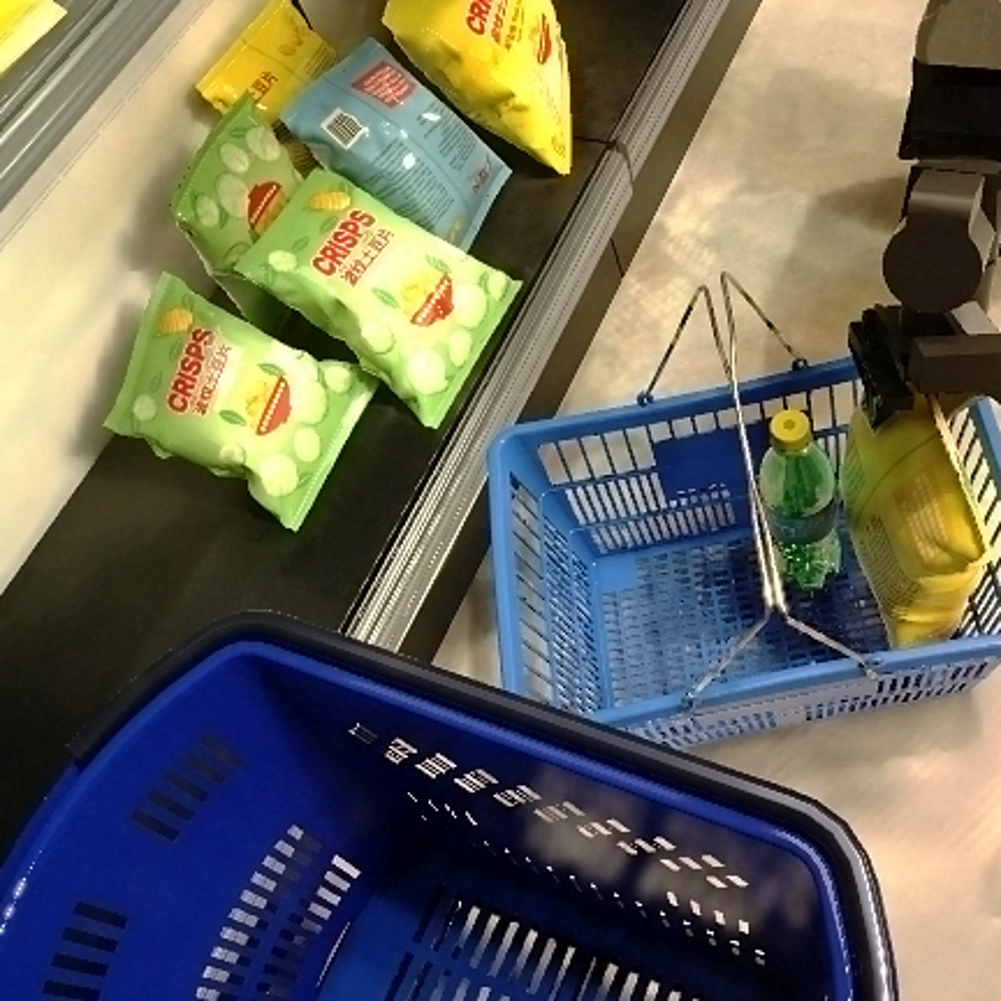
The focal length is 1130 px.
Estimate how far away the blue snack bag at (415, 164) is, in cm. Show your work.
Actual span ≈ 18.5 cm
Edge pixels: (321, 76), (479, 224)
Span in pixels = sqrt((479 - 321)^2 + (224 - 76)^2) = 216 px
Distance = focal length * actual span / span in pixels = 1130 * 18.5 / 216 = 96.8 cm
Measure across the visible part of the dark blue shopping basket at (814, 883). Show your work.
Actual span ≈ 43.0 cm
Edge pixels: (28, 824), (848, 824)
Span in pixels = 848 - 28 = 820 px
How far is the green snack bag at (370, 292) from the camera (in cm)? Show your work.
Actual span ≈ 19.9 cm
Edge pixels: (266, 231), (478, 356)
Span in pixels = sqrt((478 - 266)^2 + (356 - 231)^2) = 246 px
Distance = focal length * actual span / span in pixels = 1130 * 19.9 / 246 = 91.4 cm
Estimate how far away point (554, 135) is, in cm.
106.6
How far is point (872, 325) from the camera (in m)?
0.795
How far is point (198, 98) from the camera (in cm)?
101.4
